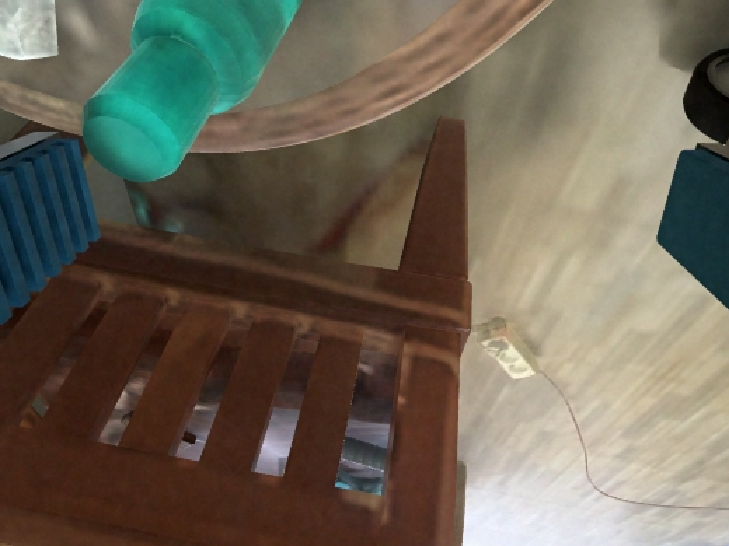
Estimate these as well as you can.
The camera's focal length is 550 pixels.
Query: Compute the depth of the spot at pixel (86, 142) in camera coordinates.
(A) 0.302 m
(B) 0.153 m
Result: B
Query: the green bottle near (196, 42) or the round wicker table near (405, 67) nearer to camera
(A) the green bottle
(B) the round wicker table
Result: A
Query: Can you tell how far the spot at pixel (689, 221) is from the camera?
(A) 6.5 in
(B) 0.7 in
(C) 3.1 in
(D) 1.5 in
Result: C
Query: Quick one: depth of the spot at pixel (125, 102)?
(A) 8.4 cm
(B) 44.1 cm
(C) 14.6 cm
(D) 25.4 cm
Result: C
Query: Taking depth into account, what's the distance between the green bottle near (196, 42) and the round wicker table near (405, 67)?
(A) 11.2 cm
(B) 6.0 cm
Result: A
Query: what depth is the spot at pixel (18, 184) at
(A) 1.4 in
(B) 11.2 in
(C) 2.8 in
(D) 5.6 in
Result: C
